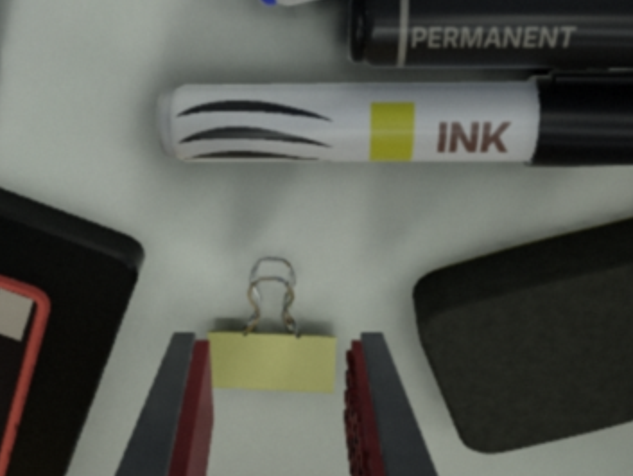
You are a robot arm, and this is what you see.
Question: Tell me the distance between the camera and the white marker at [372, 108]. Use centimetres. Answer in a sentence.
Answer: In camera coordinates, the white marker at [372, 108] has a depth of 16.1 cm.

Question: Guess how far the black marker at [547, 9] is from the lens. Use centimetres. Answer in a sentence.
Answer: The black marker at [547, 9] sits 14.9 cm from the camera.

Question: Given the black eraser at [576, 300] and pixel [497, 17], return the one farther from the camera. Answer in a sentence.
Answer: In terms of distance to the camera, between the black eraser at [576, 300] and pixel [497, 17] the larger belongs to the black eraser at [576, 300].

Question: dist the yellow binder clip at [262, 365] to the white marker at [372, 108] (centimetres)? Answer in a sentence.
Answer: From the yellow binder clip at [262, 365] to the white marker at [372, 108] it is 8.9 cm.

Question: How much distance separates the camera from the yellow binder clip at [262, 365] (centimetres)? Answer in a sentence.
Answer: The estimated depth of the yellow binder clip at [262, 365] from the camera is 21.3 cm.

